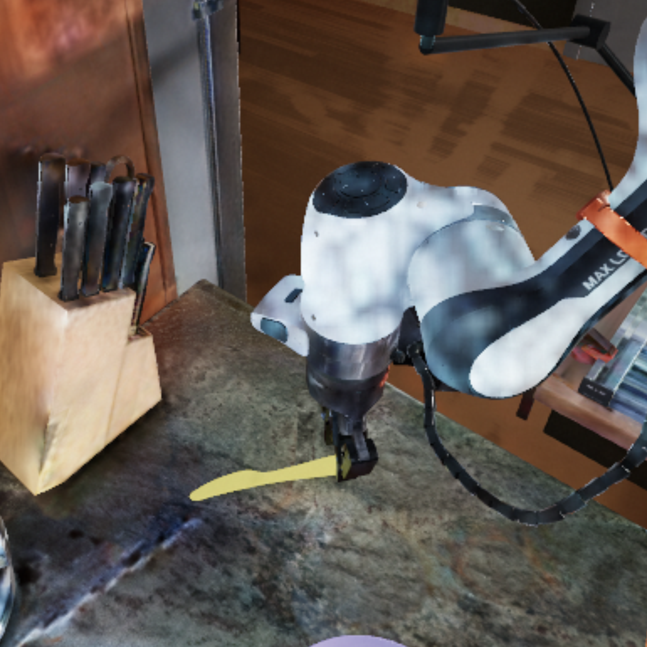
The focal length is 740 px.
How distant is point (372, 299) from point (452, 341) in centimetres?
8.3

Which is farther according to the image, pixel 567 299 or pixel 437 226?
pixel 437 226

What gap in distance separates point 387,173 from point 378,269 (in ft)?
0.24

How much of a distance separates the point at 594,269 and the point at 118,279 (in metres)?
0.44

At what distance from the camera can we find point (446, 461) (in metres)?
0.60

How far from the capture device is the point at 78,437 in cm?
76.7

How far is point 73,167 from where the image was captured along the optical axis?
2.114ft

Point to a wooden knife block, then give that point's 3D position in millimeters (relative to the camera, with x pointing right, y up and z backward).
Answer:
(74, 365), at (-240, -41, -704)

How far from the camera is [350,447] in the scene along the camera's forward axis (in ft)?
2.31

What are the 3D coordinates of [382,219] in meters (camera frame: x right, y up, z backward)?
(0.042, 0.075, -0.539)

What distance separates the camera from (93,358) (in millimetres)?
723

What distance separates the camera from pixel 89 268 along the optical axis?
0.68 metres

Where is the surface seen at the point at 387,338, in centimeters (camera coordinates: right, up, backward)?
(5.2, -1.2, -63.2)

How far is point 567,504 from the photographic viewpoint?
0.52m

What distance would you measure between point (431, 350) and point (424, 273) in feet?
0.21

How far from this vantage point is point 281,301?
2.225 ft

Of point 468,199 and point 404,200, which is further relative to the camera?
point 468,199

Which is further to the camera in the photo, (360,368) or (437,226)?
(360,368)
